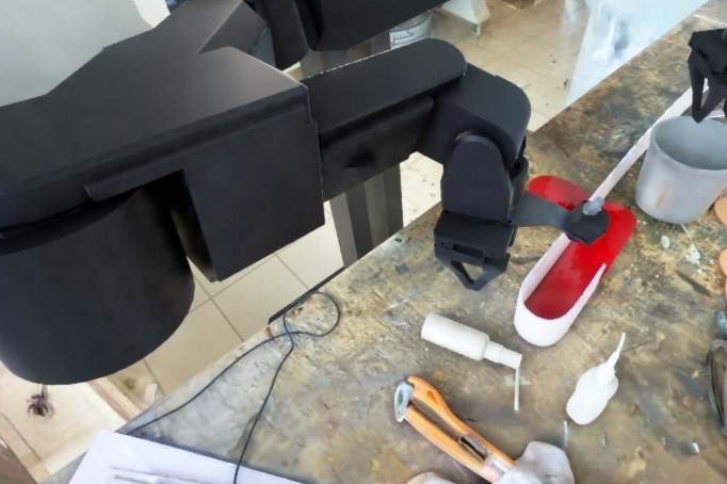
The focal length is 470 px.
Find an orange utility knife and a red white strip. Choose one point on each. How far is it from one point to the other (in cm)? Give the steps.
Orange utility knife: at (465, 440), depth ≈ 48.3 cm
Red white strip: at (559, 281), depth ≈ 62.2 cm
Offset across the image ≈ 20.8 cm
Depth offset = 62.2 - 48.3 = 13.9 cm
Straight-line distance = √(offset across the image² + depth offset²) = √(20.8² + 13.9²) = 25.0 cm
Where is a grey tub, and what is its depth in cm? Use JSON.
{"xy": [700, 173], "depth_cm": 58.8}
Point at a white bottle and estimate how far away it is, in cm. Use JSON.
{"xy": [461, 341], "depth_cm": 54.8}
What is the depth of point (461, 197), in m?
0.39
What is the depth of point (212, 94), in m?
0.23
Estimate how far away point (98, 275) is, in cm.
20.2
